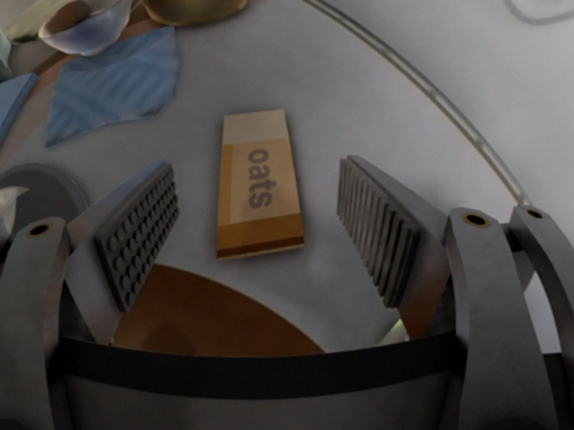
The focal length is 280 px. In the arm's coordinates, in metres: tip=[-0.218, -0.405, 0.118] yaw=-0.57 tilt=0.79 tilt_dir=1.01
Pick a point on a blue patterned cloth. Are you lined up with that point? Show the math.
Blue patterned cloth: pixel (126, 85)
Going straight down, the gripper lands at: (259, 225)
Error right in the image ~ -0.111 m
Error up in the image ~ 0.128 m
Image right, in the arm's axes = (cos(yaw), sin(yaw)) = (cos(-0.57), sin(-0.57)) = (0.842, -0.540)
Image up, in the arm's axes = (-sin(yaw), cos(yaw)) = (0.540, 0.842)
Move = error right * image right + error up * image up = -0.111 * (0.842, -0.540) + 0.128 * (0.540, 0.842) = (-0.024, 0.168) m
Target = tip + move = (-0.218, -0.405) + (-0.024, 0.168) = (-0.242, -0.237) m
Distance to move = sqrt((-0.024)**2 + 0.168**2) = 0.170 m
Lined up (within 0.02 m)? 0.170 >= 0.02, so no
